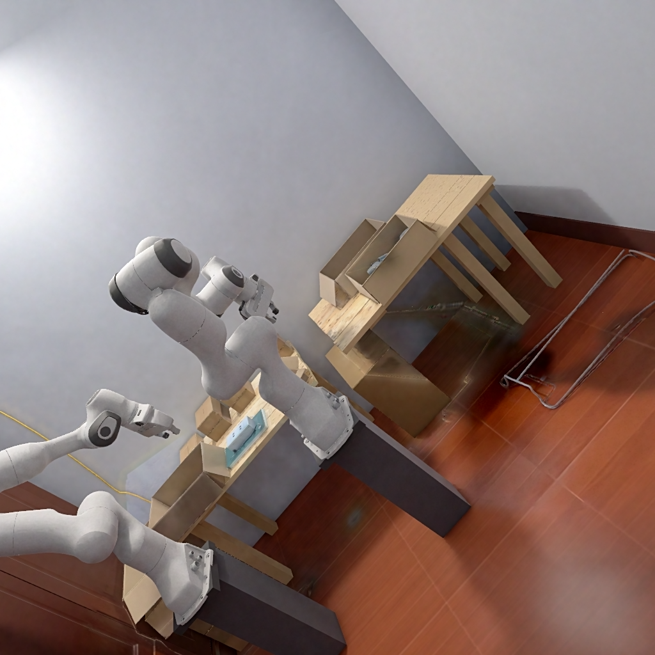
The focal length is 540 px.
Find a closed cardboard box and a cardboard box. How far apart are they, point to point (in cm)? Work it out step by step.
Closed cardboard box: pixel (212, 405), depth ≈ 217.2 cm
Cardboard box: pixel (393, 397), depth ≈ 207.5 cm
Offset in the image plane ≈ 72.7 cm
Depth offset = 217.2 − 207.5 = 9.7 cm
Straight-line distance = √(offset in the image plane² + depth offset²) = √(72.7² + 9.7²) = 73.3 cm
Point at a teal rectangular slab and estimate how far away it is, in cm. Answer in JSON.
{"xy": [231, 462], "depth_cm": 191.8}
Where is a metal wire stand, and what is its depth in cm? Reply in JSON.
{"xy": [558, 325], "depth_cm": 193.8}
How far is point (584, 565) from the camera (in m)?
1.38
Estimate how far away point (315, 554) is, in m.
2.17
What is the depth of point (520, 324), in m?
2.12
